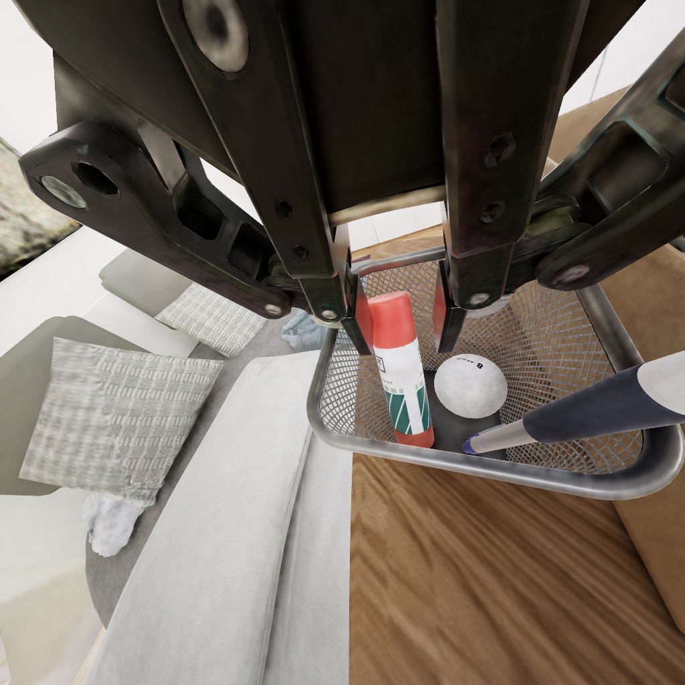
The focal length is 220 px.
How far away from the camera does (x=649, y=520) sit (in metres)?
0.091

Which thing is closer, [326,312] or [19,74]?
[326,312]

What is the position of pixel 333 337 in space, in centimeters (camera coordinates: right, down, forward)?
(-0.4, -0.2, 10.5)

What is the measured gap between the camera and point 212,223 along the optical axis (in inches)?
2.67

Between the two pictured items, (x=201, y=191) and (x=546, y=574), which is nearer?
(x=201, y=191)

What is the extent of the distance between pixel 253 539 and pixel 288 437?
18.0 cm

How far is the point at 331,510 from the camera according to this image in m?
0.443

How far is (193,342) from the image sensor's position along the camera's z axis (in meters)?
1.408

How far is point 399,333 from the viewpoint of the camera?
4.58 inches

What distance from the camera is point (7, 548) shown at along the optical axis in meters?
0.812

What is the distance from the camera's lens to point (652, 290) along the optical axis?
0.241 ft

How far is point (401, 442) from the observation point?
0.147 meters

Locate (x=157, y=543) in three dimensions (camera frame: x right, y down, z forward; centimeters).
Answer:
(-36.3, 39.5, 42.5)

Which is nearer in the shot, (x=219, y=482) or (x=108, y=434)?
(x=219, y=482)

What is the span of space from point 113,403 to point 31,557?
0.811m

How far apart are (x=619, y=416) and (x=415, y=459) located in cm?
4.5

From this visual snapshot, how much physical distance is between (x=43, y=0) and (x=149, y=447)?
101.6 centimetres
